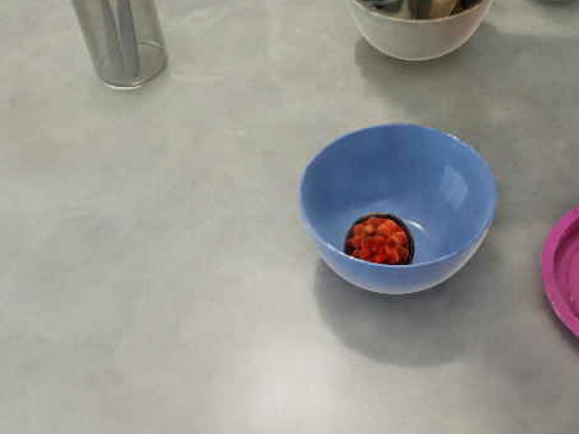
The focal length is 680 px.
**Question:** which of the clear glass jar seen at (x=136, y=36) and the blue bowl seen at (x=423, y=192) does the camera see from farther away
**Answer:** The farther one is the clear glass jar.

**Question:** What's the straight distance from the point at (x=256, y=204) over to the clear glass jar seen at (x=136, y=36)?
**Answer:** Estimated: 8.8 inches.

**Question:** camera to the point at (x=496, y=323) distance pls
**Answer:** 20.5 inches from the camera.

